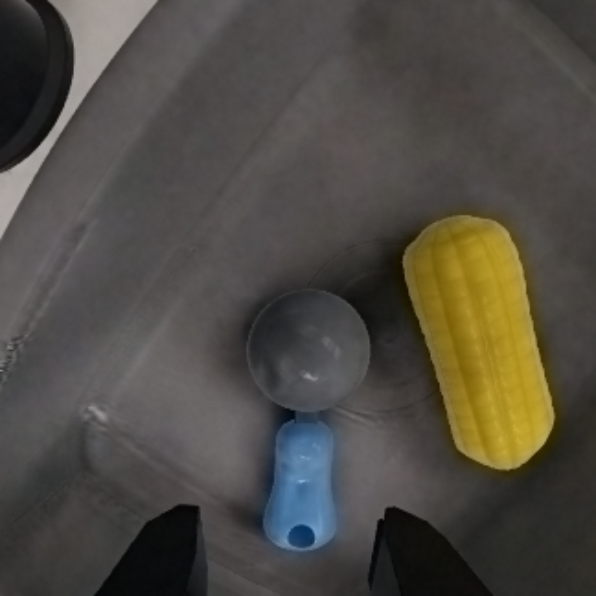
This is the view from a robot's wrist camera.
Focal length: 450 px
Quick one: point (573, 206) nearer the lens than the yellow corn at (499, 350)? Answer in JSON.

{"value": false}

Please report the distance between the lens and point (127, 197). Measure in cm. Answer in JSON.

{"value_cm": 7.4}

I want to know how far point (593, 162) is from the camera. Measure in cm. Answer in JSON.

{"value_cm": 12.9}

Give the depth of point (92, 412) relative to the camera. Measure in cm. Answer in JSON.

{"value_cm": 14.1}

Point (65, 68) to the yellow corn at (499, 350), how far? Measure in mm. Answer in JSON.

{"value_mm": 112}

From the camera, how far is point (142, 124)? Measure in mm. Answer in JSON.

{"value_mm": 63}

